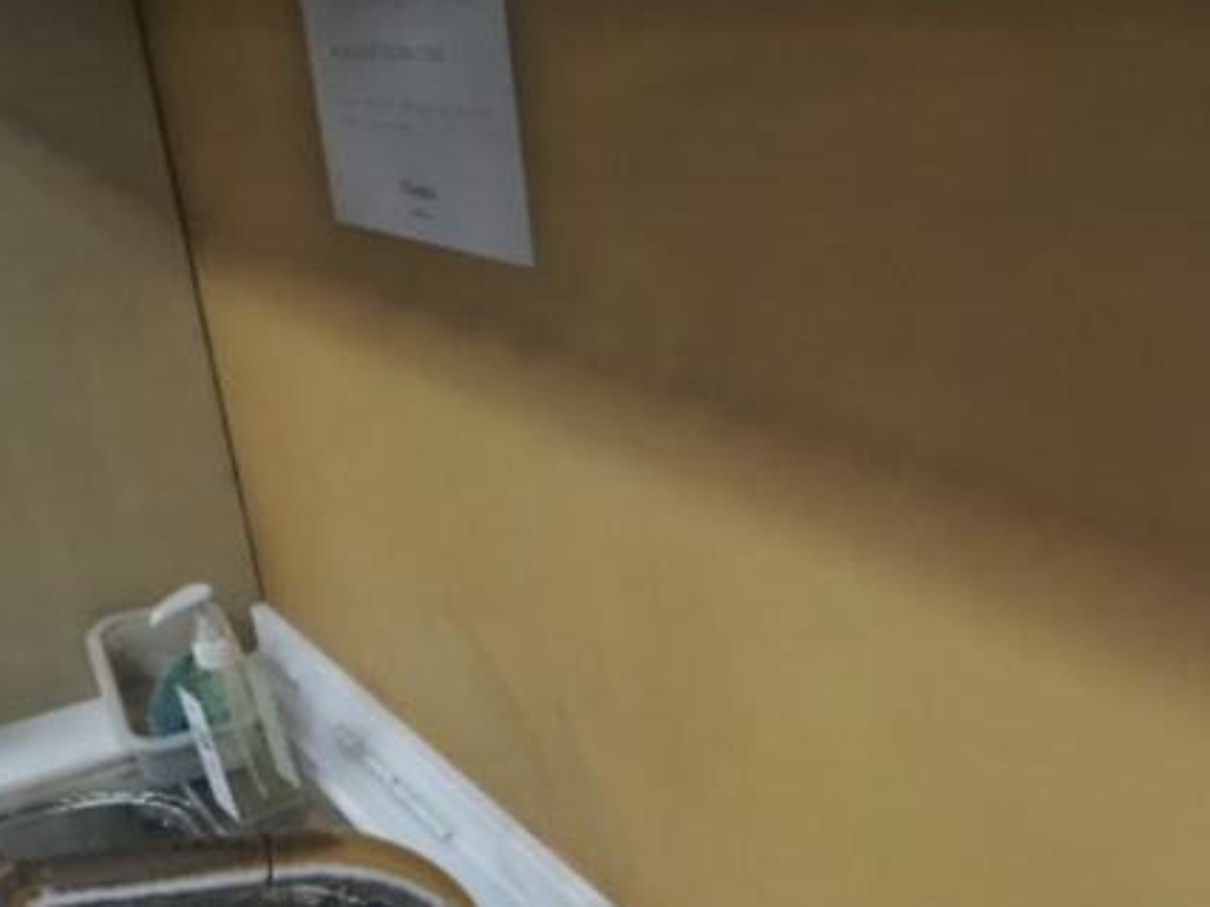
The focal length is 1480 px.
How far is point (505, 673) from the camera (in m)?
1.044
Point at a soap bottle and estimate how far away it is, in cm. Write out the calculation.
Pixel: (236, 710)
Edges: (217, 669), (266, 815)
Size in pixels = sqrt((266 - 217)^2 + (815 - 669)^2) = 154 px
Real size: about 13.6 cm
Depth = focal length * real size / size in pixels = 1480 * 13.6 / 154 = 130.7 cm
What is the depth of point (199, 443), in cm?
144.3
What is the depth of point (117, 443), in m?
1.398
